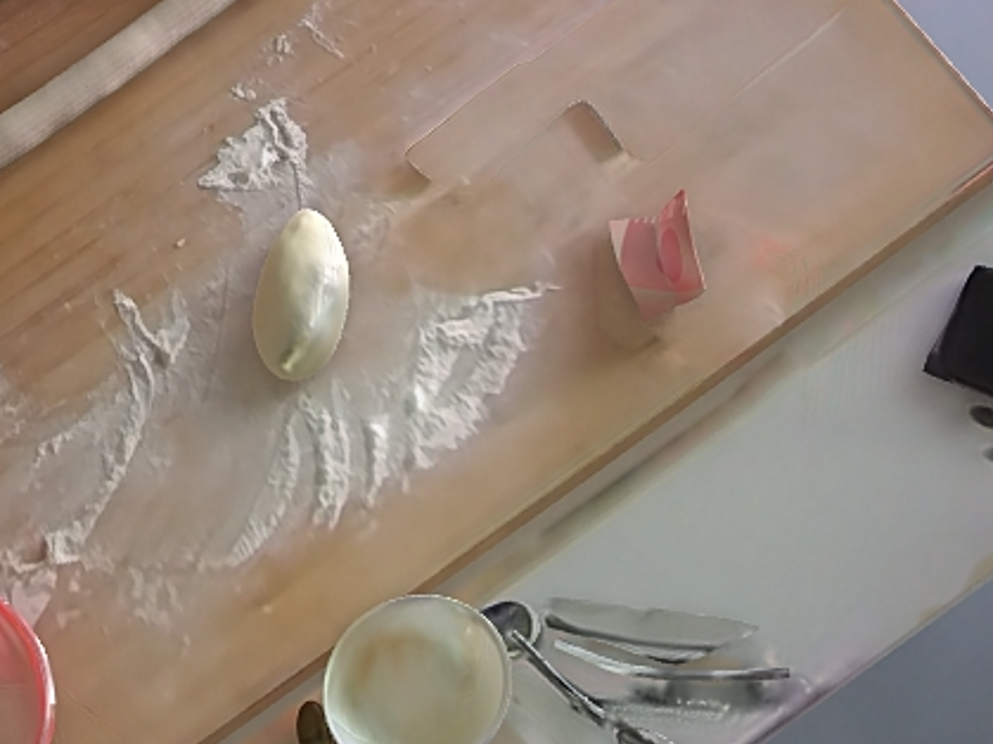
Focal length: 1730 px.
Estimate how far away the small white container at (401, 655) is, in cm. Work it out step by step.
Physical size ≈ 11.1 cm
Edge pixels: (322, 688), (511, 688)
Apparent size = 511 − 322 = 189 px
Distance = focal length × physical size / apparent size = 1730 × 11.1 / 189 = 101.6 cm
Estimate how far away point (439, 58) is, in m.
1.12
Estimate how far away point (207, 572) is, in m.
1.05
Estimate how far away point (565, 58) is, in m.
1.12
